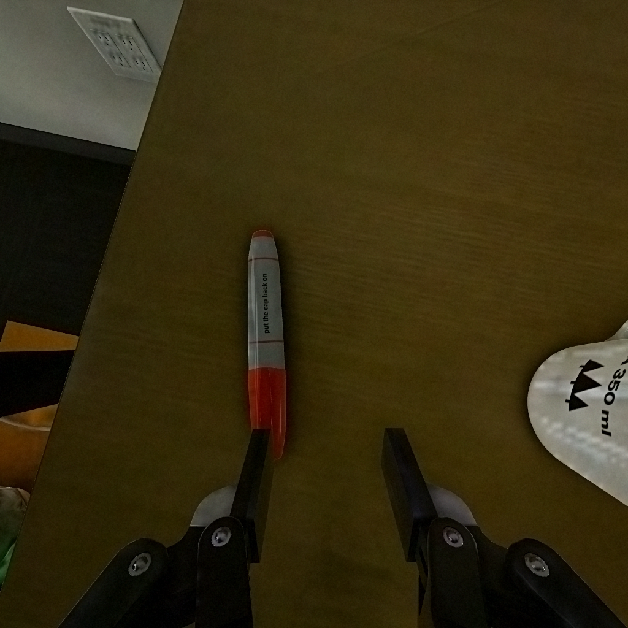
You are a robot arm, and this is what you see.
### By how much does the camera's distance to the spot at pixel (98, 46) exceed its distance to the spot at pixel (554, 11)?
Roughly 33.1 cm farther from the camera.

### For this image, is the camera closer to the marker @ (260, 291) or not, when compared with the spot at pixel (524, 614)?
nope

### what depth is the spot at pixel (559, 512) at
Looks like 16.9 cm.

